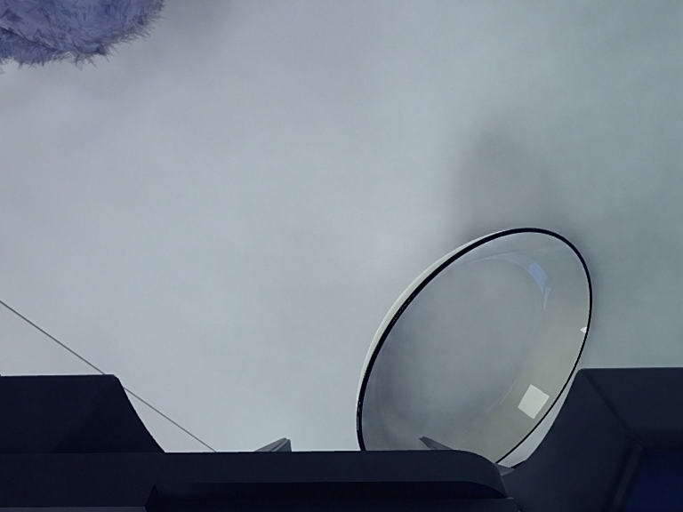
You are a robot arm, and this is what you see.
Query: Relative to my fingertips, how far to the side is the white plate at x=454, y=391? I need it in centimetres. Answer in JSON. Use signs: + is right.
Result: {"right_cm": 7.0}
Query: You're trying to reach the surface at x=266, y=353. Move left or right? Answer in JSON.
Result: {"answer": "left"}
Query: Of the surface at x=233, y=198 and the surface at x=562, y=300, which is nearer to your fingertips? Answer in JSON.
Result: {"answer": "surface at x=562, y=300"}
